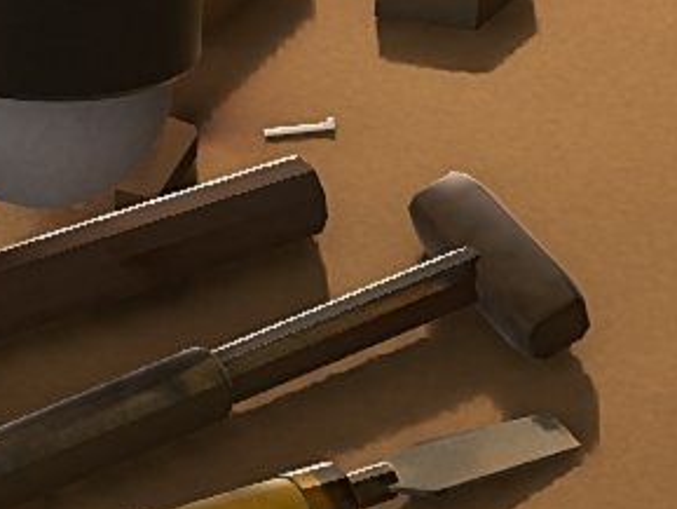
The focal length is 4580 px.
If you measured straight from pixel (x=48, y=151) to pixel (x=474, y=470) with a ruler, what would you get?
1.6ft
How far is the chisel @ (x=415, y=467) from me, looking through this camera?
6.0ft
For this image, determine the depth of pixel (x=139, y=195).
6.4ft
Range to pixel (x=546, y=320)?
6.2ft
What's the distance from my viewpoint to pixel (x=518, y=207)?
6.5ft
